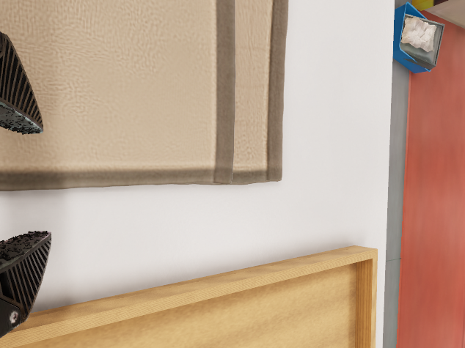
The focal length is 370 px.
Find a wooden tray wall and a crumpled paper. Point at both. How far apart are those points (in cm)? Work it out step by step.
Wooden tray wall: pixel (67, 320), depth: about 20.7 cm
Crumpled paper: pixel (411, 35), depth: about 165.5 cm
Offset in the image plane: about 139.1 cm
Depth offset = 165.5 - 20.7 = 144.8 cm
Straight-line distance = sqrt(offset in the image plane^2 + depth offset^2) = sqrt(139.1^2 + 144.8^2) = 200.8 cm
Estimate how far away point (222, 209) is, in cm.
28.7
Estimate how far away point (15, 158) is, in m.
0.20
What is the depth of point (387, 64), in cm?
37.8
